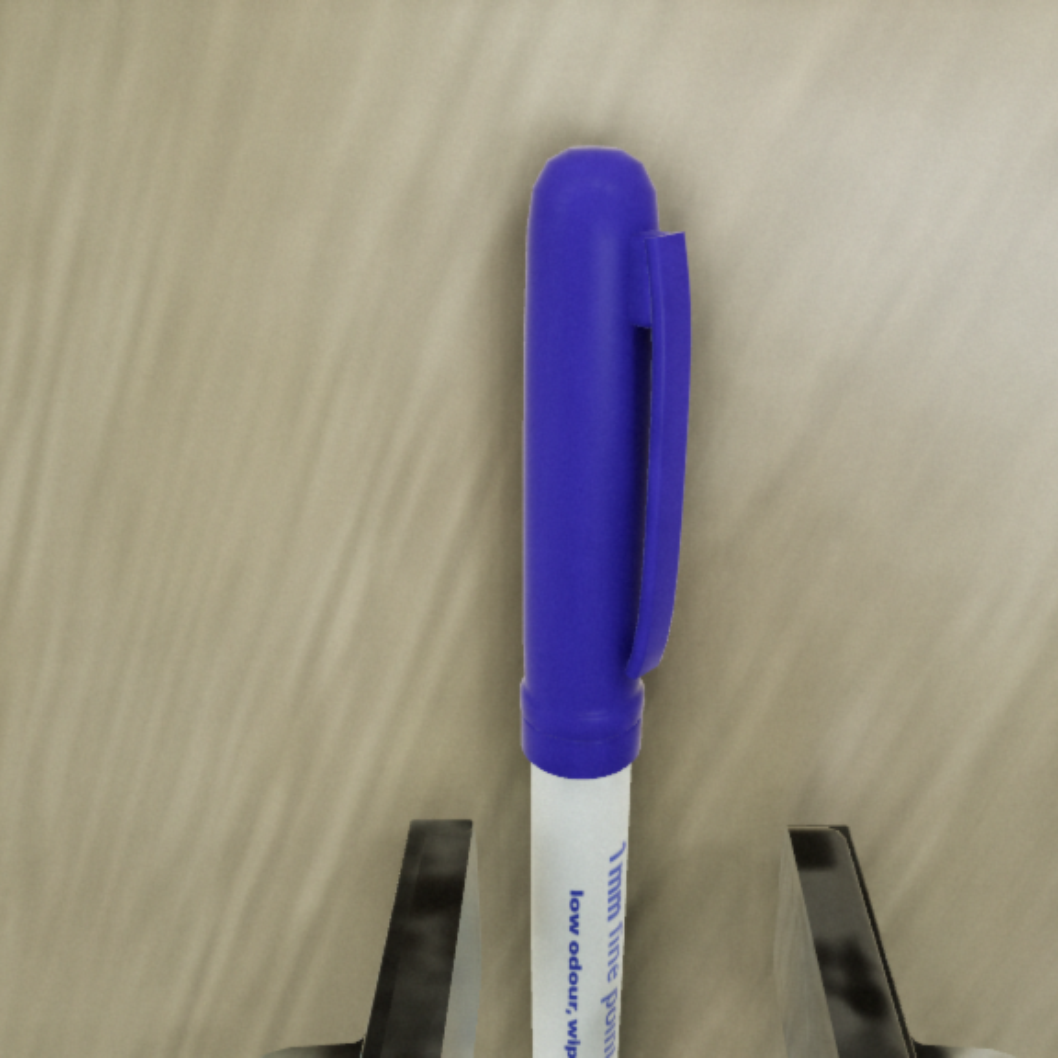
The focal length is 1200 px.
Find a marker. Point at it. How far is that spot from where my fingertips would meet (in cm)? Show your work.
Where the fingertips would meet: at (624, 893), depth ≈ 13.4 cm
Marker: at (566, 1009), depth ≈ 14.0 cm
Ahead = object depth - fingertip depth = 14.0 - 13.4 = 0.6 cm
Right of the fingertips ≈ -0.7 cm
Down from the fingertips ≈ 1.5 cm
Distance = √(ahead² + right² + down²) = √(0.6² + (-0.7)² + 1.5²) = 1.8 cm
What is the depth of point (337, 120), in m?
0.111
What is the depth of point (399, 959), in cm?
11.0
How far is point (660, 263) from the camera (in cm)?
10.1
